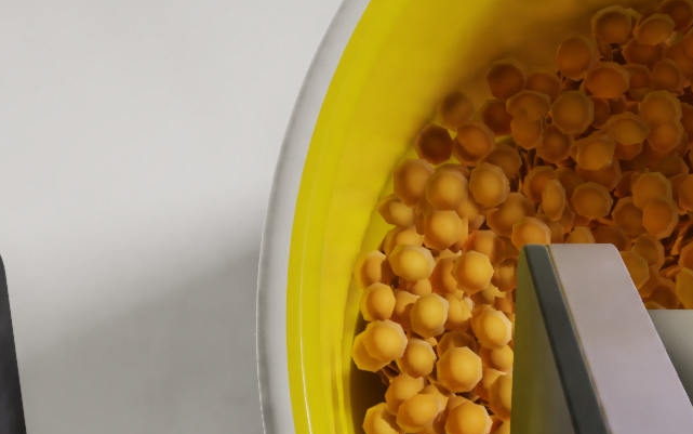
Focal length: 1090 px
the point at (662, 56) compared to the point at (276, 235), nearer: The point at (276, 235).
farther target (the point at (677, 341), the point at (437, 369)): The point at (437, 369).
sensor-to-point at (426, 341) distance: 4.2 inches.
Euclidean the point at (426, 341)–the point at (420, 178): 0.6 inches.
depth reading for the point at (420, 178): 4.3 inches.
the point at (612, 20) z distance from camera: 4.3 inches.
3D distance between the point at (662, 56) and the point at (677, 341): 2.0 inches.
